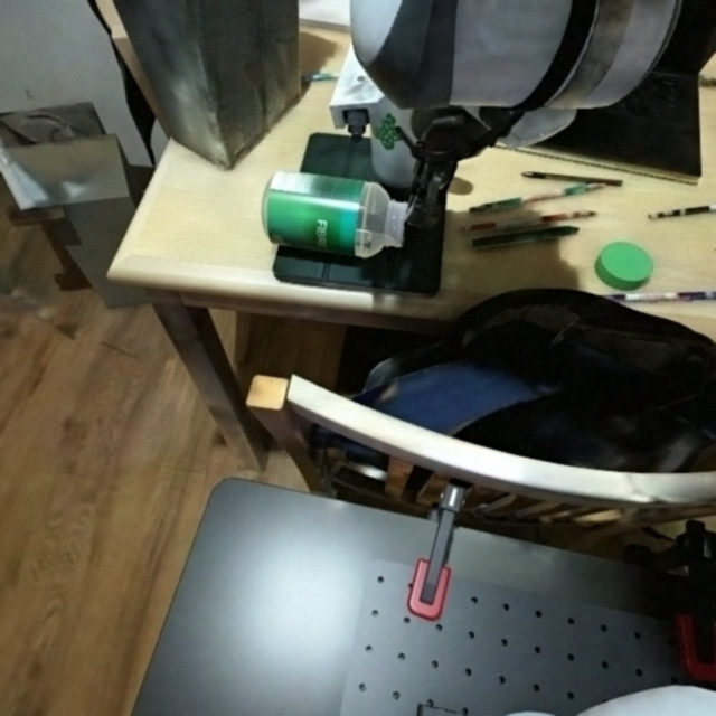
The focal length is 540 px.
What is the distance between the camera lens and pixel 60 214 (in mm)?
1196

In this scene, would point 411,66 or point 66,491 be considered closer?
point 411,66

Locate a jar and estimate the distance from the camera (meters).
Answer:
[289, 223], 0.577 meters

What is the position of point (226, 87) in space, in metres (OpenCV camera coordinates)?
(-0.154, -0.316, 0.630)

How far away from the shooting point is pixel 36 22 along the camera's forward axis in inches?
52.62

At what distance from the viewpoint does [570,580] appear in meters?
0.453

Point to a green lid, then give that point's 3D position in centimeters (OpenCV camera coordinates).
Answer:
(631, 258), at (31.5, -11.4, 62.2)

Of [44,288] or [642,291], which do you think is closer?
[642,291]

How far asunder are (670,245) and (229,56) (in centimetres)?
56.6

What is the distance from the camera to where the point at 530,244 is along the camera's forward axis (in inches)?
25.85

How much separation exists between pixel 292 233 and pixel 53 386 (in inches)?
44.42

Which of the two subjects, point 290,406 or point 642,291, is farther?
point 642,291

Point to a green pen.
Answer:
[550,234]

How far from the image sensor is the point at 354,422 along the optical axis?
0.427m

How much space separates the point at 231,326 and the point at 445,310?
100.7cm

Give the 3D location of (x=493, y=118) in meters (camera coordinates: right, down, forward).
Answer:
(0.101, -0.177, 0.399)

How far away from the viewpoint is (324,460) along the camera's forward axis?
752 millimetres

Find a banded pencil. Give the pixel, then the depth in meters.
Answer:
[482, 207], 0.677 meters

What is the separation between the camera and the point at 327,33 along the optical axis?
88.4 centimetres

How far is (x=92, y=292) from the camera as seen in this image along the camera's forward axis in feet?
5.157

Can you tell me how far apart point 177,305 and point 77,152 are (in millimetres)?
830
